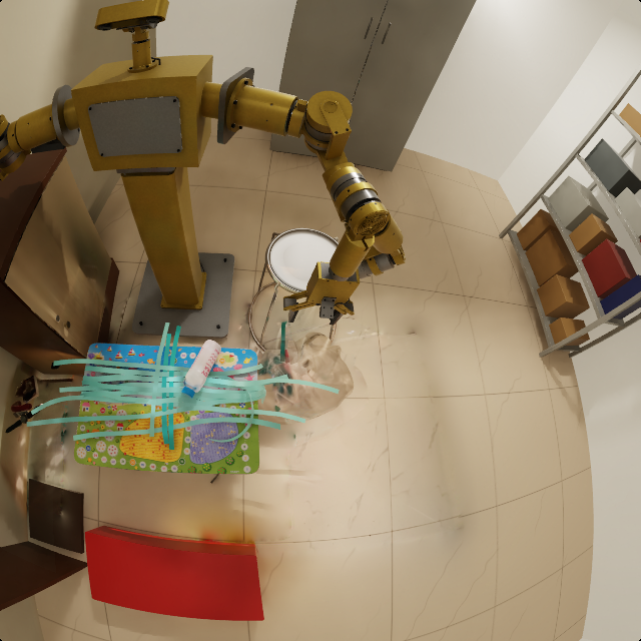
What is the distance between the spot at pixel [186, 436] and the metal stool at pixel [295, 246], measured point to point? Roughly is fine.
About 0.71m.
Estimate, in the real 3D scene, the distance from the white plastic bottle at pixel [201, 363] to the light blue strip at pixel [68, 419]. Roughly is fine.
About 0.50m.
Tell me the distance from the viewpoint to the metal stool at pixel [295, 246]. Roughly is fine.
About 1.03m.
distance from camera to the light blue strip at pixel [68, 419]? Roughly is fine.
About 0.72m.
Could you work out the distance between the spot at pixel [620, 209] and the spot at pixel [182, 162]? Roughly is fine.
About 2.13m.
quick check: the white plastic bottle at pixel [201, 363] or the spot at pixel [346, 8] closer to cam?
The white plastic bottle at pixel [201, 363].
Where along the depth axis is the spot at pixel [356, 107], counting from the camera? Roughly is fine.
About 1.61m.
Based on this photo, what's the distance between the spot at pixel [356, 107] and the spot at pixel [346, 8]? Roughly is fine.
About 0.66m.
